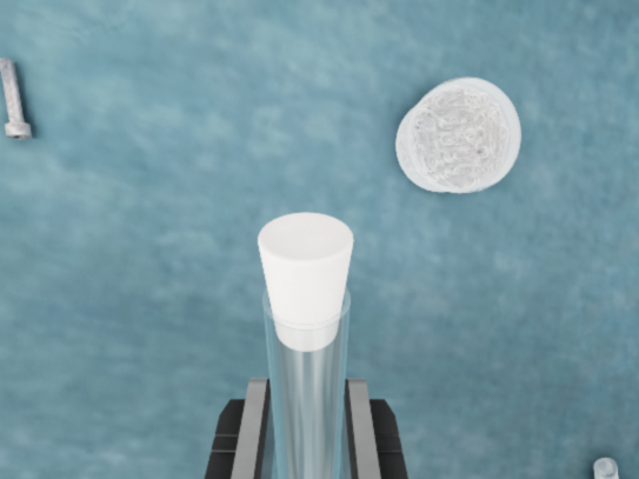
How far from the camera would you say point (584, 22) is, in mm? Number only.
261

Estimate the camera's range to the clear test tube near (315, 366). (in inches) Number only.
3.6

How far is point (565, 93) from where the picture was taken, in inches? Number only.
10.3

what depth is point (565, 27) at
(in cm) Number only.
25.9

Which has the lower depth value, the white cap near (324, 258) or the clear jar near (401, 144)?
white cap

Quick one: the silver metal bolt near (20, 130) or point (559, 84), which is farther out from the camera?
point (559, 84)

